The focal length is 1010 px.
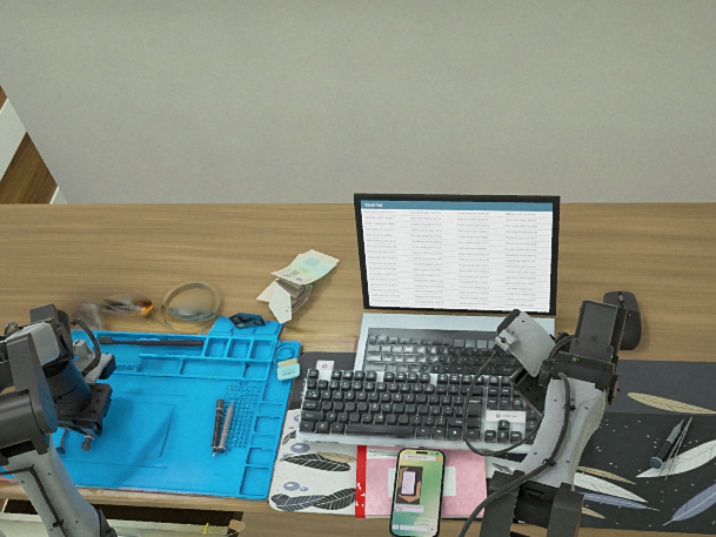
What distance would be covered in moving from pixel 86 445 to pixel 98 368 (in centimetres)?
12.9

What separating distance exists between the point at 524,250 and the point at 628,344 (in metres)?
0.227

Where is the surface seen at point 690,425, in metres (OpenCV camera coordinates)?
(0.503, 0.238, 1.518)

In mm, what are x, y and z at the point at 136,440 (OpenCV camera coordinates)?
(-358, 278, 1623)

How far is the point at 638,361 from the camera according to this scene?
160.5cm

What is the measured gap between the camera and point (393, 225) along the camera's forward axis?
5.270ft

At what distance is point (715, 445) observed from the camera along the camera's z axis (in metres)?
1.492

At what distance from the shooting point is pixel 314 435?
1.553 meters

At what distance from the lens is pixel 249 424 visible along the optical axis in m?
1.618

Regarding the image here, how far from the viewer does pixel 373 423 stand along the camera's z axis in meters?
1.548

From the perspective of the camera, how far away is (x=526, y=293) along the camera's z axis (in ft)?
5.361

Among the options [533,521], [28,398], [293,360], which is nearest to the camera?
[533,521]

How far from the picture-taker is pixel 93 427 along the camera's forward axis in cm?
158.1

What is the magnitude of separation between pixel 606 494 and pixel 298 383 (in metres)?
0.520

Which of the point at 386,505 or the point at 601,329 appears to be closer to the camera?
the point at 601,329

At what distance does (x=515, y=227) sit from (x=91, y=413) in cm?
71.5

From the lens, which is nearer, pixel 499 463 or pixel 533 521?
pixel 533 521
